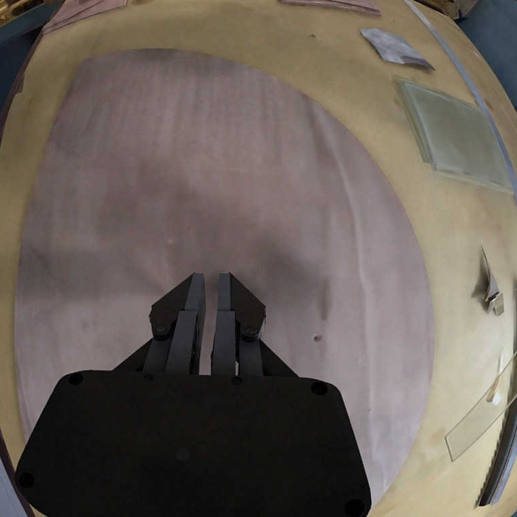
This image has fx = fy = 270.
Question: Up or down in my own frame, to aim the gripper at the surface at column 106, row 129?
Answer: up

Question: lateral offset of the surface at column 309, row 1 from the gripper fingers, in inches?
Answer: right 4.9 in

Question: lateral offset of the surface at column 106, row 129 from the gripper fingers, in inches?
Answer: left 4.1 in

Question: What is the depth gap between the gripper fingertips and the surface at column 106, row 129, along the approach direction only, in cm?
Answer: approximately 10.4 cm

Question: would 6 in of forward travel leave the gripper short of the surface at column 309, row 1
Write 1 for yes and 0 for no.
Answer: 1

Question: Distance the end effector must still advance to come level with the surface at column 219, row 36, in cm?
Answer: approximately 18.3 cm

